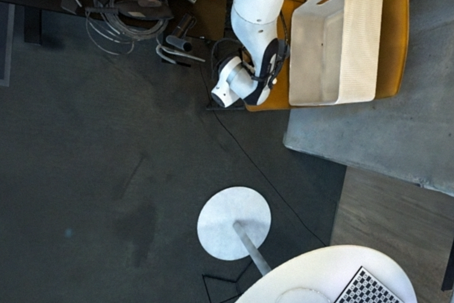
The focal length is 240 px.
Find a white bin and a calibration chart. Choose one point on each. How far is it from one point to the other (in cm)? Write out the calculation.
White bin: pixel (353, 19), depth ≈ 74.2 cm
Calibration chart: pixel (367, 299), depth ≈ 87.0 cm
Difference across the image ≈ 95.8 cm
Depth difference = 87.0 − 74.2 = 12.8 cm
Total distance = √(difference across the image² + depth difference²) = √(95.8² + 12.8²) = 96.7 cm
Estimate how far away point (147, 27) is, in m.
0.843
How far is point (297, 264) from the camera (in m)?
0.767
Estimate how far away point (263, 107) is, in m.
1.000
